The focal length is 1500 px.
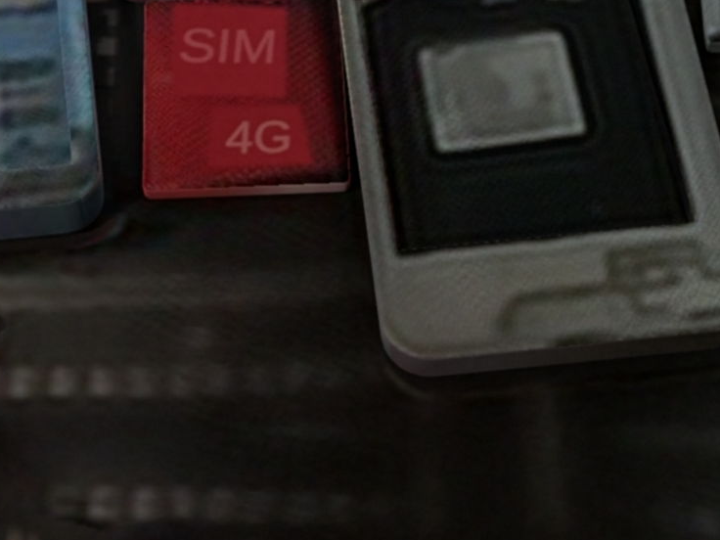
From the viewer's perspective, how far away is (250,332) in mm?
287

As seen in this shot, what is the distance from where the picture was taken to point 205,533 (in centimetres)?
26.7

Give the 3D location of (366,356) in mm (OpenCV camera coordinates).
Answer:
(1, 16, 286)

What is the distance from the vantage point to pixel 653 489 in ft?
0.891

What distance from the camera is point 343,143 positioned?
300 millimetres

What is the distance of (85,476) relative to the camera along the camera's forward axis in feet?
0.888

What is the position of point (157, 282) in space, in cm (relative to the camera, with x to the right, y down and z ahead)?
(-3.9, 0.2, 29.1)

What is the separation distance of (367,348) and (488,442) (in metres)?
0.029

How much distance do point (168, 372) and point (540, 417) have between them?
0.230 ft

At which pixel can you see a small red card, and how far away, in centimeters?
(247, 97), 30.4 centimeters

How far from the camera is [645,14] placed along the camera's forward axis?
304 millimetres

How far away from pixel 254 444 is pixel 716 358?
88 mm

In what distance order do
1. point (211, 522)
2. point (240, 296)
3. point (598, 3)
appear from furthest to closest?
point (598, 3) > point (240, 296) > point (211, 522)

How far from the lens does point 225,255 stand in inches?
11.60

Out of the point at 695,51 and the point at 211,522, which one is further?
the point at 695,51

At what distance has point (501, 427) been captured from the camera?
0.279 meters

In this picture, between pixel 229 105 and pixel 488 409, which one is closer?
pixel 488 409
